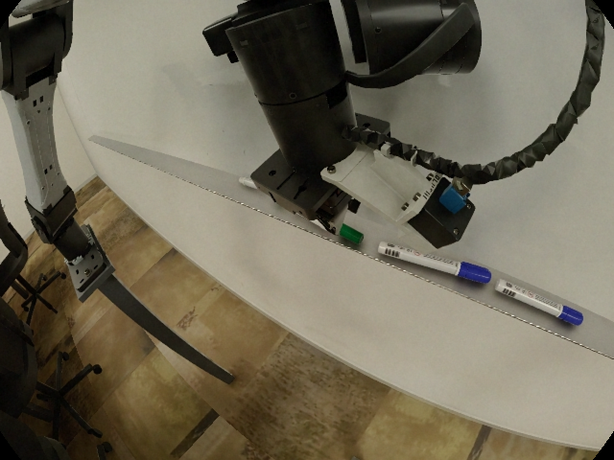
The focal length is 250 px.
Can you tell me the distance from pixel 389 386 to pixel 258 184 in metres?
0.99

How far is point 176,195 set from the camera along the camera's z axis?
83.5 centimetres

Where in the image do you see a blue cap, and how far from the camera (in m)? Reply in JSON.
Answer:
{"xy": [474, 270], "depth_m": 0.235}

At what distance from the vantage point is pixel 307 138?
14.1 cm

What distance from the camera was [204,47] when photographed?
0.915 feet

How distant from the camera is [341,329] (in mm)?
715

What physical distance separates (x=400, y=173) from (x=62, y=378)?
192.8 centimetres

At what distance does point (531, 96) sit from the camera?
12.2 cm

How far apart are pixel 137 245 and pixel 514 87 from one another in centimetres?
204.6

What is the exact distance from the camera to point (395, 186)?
15.0cm

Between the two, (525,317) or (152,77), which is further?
(152,77)

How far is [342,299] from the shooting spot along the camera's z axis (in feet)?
1.91

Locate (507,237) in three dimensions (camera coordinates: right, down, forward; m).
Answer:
(0.215, 0.008, 0.211)

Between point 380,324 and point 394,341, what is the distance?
0.256ft

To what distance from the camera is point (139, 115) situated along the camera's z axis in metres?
0.55

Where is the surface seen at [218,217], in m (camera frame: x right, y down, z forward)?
(-0.260, -0.038, 0.709)

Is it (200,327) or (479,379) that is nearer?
(479,379)

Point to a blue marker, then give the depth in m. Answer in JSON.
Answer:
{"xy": [409, 254], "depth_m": 0.268}

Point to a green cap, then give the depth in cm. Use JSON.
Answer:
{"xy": [355, 238], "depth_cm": 29.8}

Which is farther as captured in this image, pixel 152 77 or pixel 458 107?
pixel 152 77
